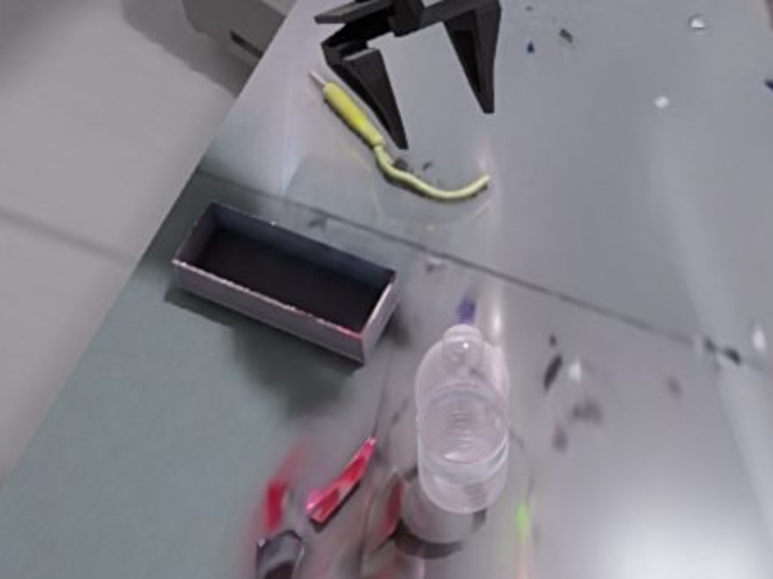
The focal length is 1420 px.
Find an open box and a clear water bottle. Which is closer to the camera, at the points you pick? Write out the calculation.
Open box: at (276, 291), depth ≈ 115.5 cm
Clear water bottle: at (447, 403), depth ≈ 90.2 cm
Depths: 90.2 < 115.5
Closer: clear water bottle
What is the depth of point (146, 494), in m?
1.06
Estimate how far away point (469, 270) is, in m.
1.16
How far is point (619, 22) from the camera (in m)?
1.31
